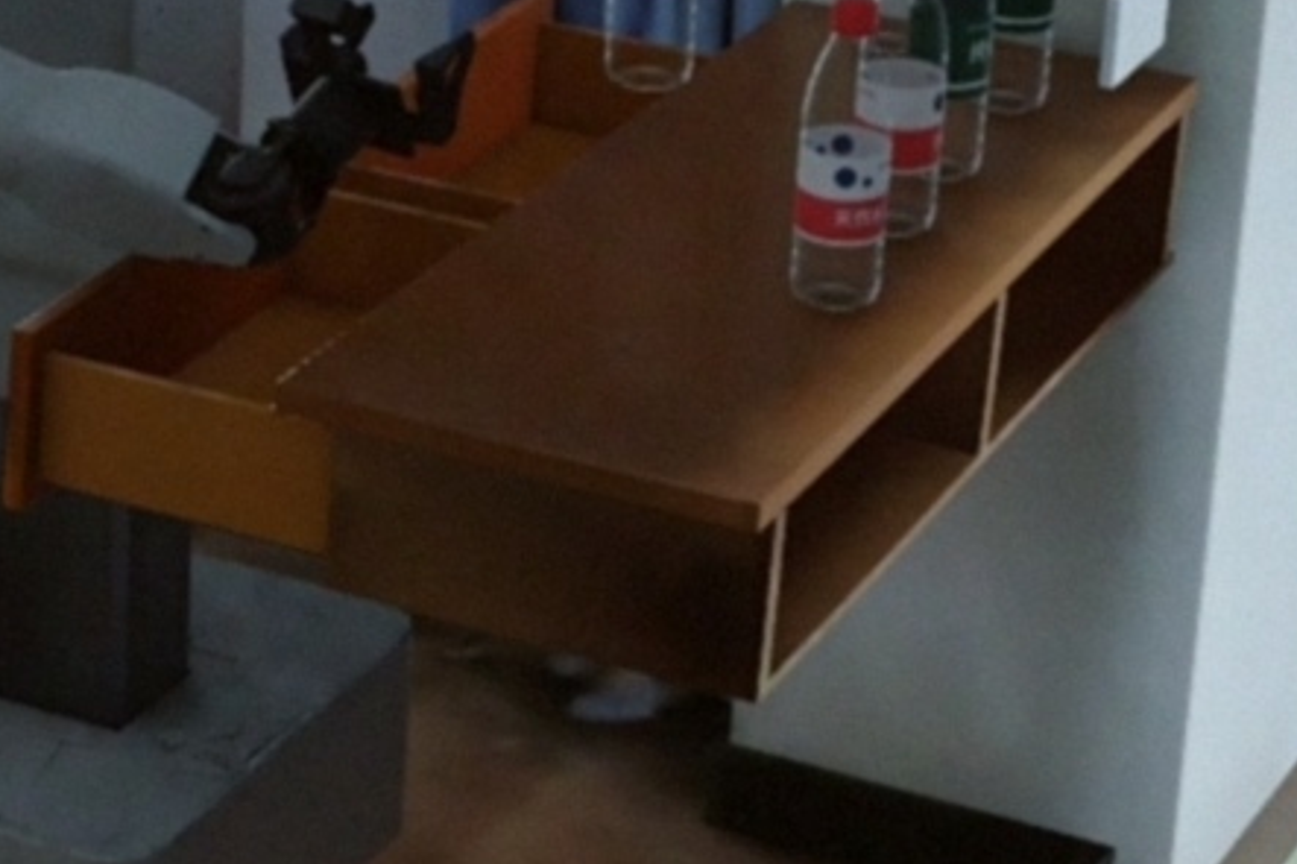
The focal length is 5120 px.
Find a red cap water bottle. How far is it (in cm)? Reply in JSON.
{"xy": [856, 188], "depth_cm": 355.5}
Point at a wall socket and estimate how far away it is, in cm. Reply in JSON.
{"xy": [1125, 36], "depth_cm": 384.4}
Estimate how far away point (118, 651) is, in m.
4.066
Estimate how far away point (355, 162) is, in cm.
396.4
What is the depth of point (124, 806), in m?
3.967
